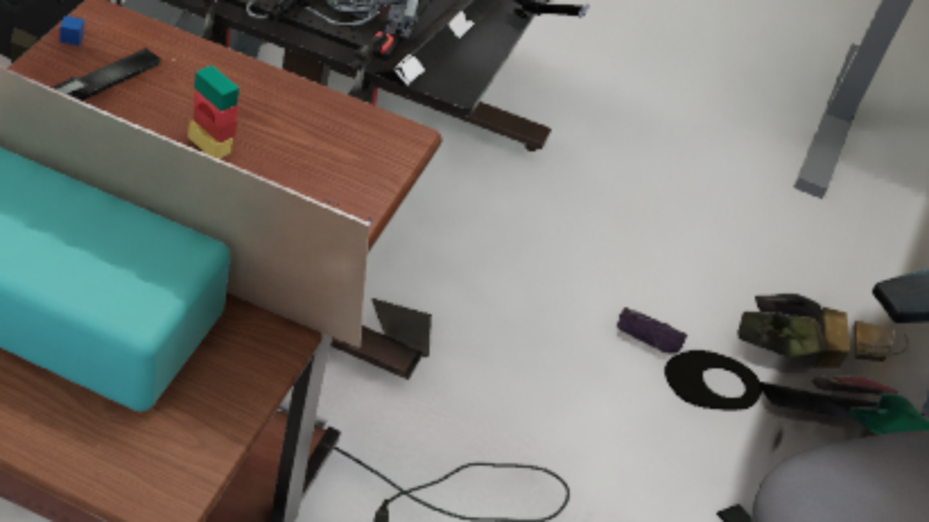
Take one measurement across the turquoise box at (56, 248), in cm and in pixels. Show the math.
Physical size ~ 24.5 cm
Edges: (12, 352), (85, 183)
Apparent size = sqrt((85 - 12)**2 + (352 - 183)**2) = 184 px
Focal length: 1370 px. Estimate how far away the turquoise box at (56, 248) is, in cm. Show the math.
Depth = focal length * physical size / apparent size = 1370 * 24.5 / 184 = 182.4 cm
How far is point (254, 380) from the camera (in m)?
1.798
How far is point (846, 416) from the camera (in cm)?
267.5
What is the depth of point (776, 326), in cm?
277.2
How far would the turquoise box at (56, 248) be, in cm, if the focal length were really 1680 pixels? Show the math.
Depth = focal length * physical size / apparent size = 1680 * 24.5 / 184 = 223.7 cm
